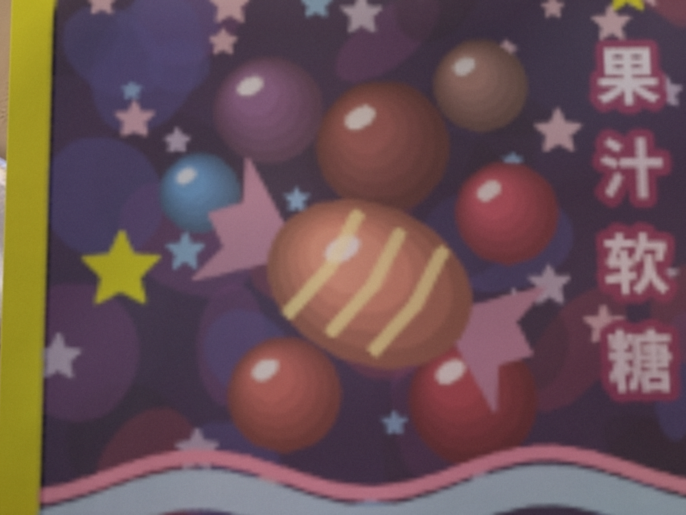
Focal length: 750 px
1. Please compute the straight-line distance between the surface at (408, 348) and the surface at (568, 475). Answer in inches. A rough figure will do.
1 inch.
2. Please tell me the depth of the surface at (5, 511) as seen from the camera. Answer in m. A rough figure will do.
0.09 meters.
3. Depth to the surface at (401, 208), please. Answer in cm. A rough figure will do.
10 centimeters.
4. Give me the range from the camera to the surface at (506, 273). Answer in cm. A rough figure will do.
10 centimeters.
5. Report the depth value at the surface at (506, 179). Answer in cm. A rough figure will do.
10 centimeters.
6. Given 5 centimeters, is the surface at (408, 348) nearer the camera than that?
No.
